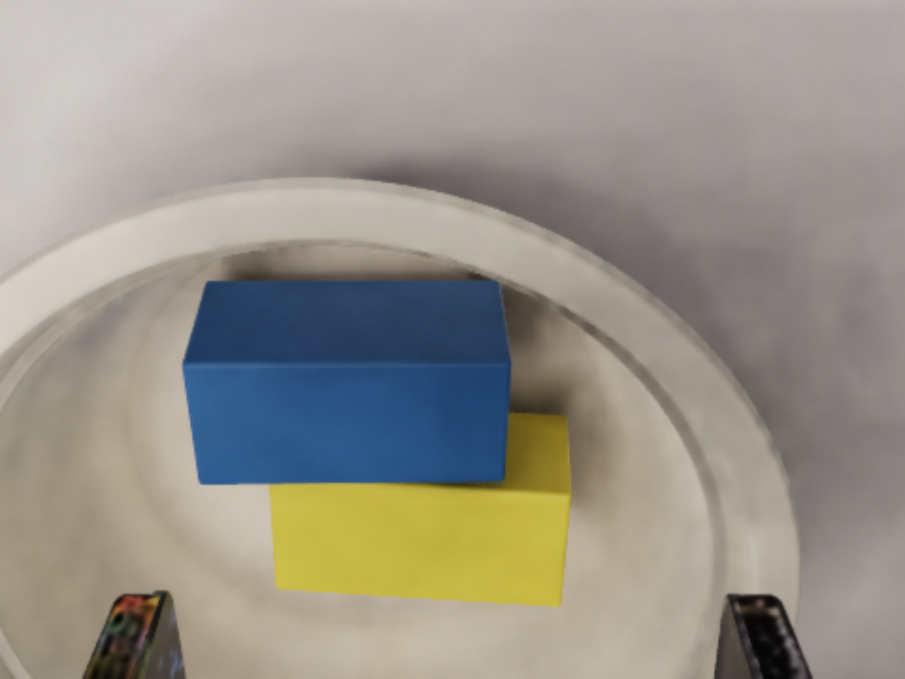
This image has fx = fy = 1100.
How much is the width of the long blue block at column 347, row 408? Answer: 3.9 cm
